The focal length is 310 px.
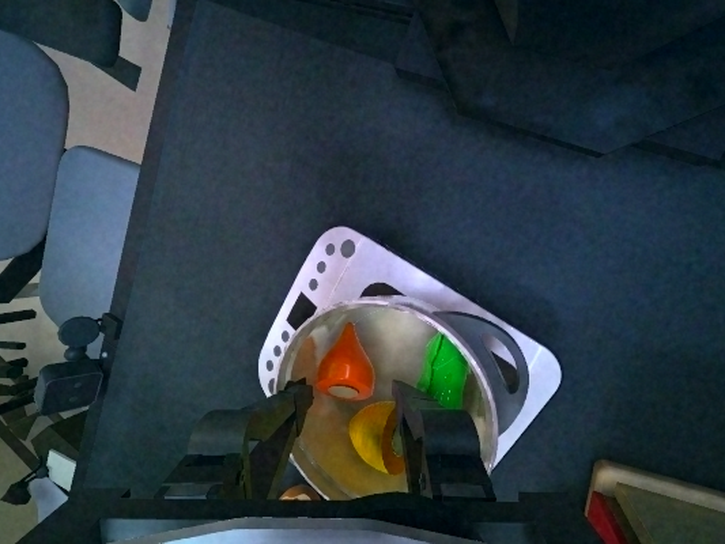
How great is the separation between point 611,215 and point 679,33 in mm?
91

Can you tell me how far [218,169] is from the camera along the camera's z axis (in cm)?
28.8

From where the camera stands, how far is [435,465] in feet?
0.332

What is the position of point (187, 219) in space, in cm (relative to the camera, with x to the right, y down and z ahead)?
(-16.7, -5.0, 30.6)

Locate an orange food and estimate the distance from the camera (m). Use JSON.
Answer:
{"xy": [333, 380], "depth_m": 0.185}

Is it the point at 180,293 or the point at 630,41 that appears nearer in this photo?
the point at 630,41

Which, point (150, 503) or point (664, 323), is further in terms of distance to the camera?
point (664, 323)

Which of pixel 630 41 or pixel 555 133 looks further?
pixel 555 133

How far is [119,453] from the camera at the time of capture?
1.215 feet

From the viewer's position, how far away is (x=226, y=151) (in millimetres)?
283

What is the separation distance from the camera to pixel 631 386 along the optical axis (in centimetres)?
18.8

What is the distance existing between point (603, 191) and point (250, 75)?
28.3 centimetres

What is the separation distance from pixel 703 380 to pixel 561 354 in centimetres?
7.6

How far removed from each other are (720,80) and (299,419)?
0.267 m

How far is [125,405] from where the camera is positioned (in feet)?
1.179

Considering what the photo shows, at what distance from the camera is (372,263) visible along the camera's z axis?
0.679 feet

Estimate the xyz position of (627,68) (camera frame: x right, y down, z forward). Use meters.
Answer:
(0.137, -0.105, 0.153)

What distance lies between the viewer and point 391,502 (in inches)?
3.02
